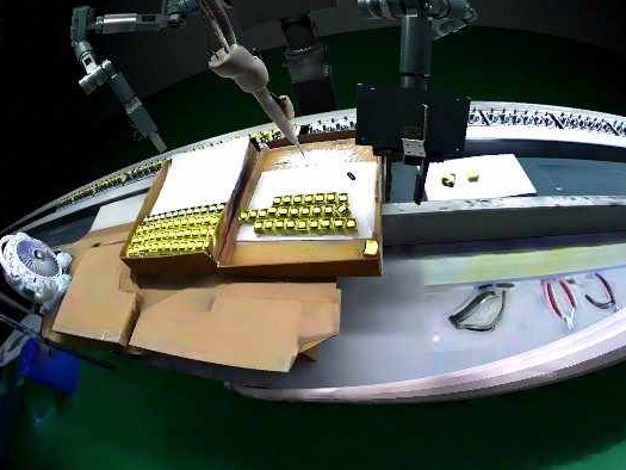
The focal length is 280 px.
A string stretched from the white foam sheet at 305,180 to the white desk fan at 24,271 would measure 86.1 cm.
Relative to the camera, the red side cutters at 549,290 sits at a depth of 42.9 cm.
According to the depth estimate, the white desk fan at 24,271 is 51.8 cm from the camera.
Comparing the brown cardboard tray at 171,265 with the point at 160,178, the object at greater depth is the point at 160,178.
